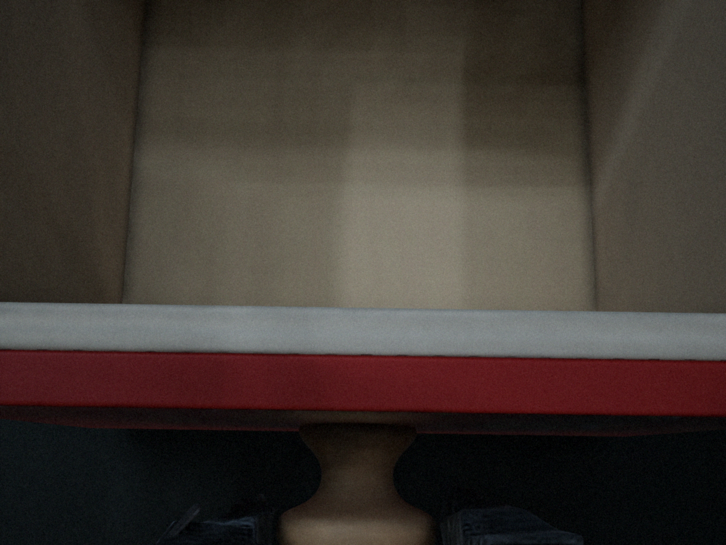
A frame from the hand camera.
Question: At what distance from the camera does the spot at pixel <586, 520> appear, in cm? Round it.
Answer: Depth: 19 cm.

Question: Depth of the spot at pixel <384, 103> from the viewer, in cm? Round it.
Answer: 19 cm.

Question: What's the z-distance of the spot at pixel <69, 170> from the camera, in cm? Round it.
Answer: Its depth is about 15 cm.

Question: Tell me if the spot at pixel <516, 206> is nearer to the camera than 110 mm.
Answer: nope

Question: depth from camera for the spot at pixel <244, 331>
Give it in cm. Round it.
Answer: 10 cm or so.

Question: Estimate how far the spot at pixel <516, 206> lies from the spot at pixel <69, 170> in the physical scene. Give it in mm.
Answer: Close to 94 mm.

